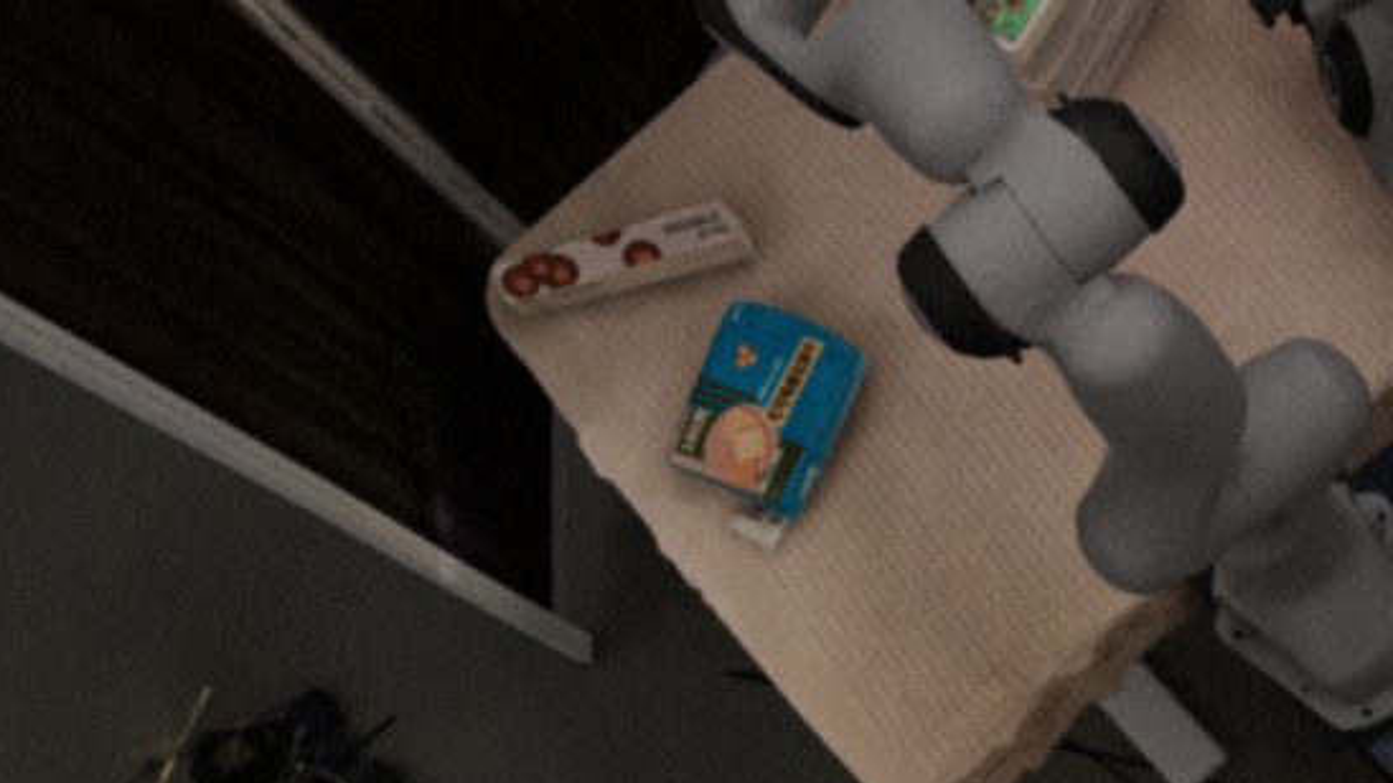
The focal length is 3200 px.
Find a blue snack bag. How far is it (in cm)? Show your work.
Location: (779, 413)
Edge pixels: (728, 490), (805, 319)
Size in pixels = √((805 − 728)² + (490 − 319)²) = 188 px
Real size ≈ 17.8 cm
Depth = focal length × real size / size in pixels = 3200 × 17.8 / 188 = 303.0 cm
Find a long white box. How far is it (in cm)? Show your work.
Location: (644, 240)
Edge pixels: (501, 290), (741, 226)
Size in pixels = √((741 − 501)² + (290 − 226)²) = 248 px
Real size ≈ 25.5 cm
Depth = focal length × real size / size in pixels = 3200 × 25.5 / 248 = 329.0 cm
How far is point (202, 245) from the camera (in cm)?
307.5
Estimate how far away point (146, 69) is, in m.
2.974
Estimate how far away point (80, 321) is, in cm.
287.8
